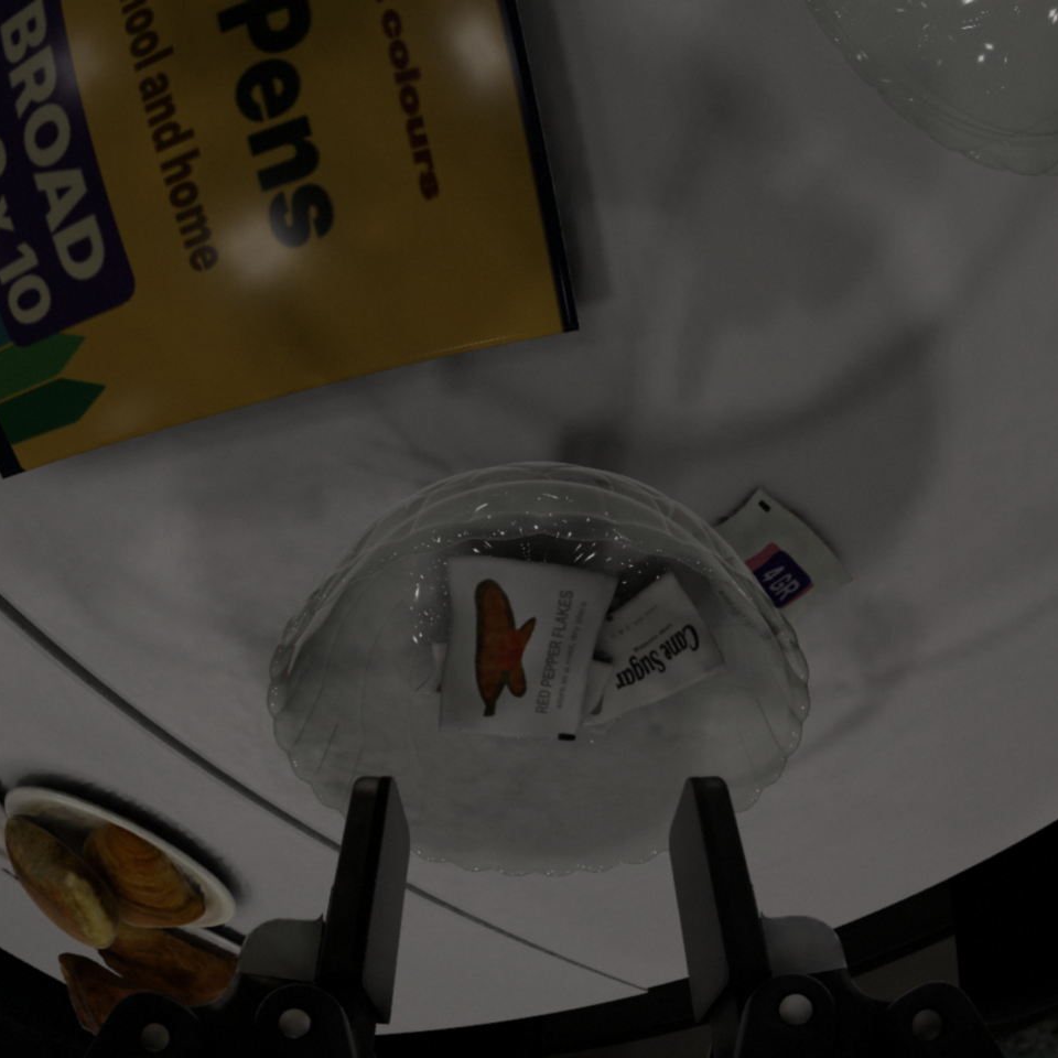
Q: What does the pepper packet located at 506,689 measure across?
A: ~4.0 centimetres
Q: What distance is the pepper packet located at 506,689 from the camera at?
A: ~18.5 centimetres
